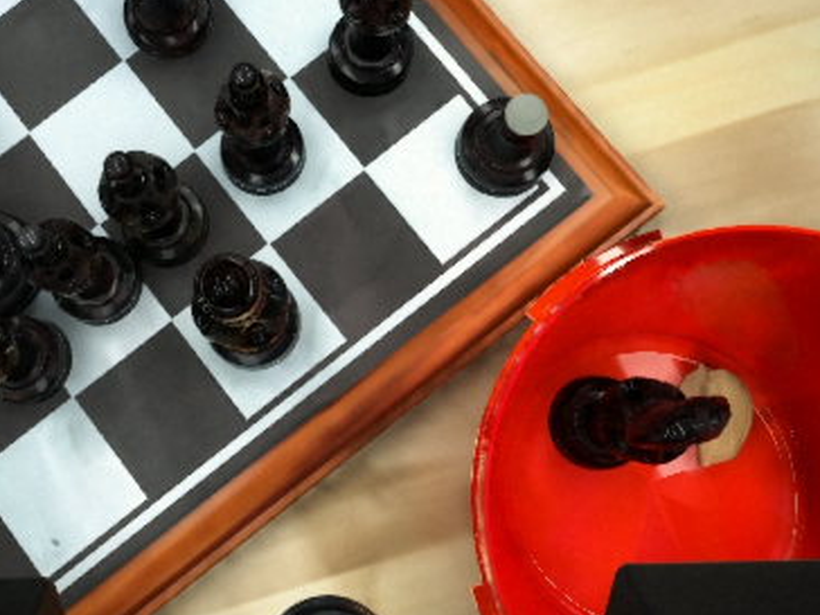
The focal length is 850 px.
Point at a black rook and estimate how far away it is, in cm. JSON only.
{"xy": [264, 316], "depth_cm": 21.4}
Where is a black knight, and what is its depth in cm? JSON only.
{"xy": [622, 408], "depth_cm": 22.6}
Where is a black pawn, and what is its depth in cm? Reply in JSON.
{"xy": [255, 93], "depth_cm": 21.7}
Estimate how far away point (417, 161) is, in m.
0.28
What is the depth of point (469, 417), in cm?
28.4
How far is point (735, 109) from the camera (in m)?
0.30
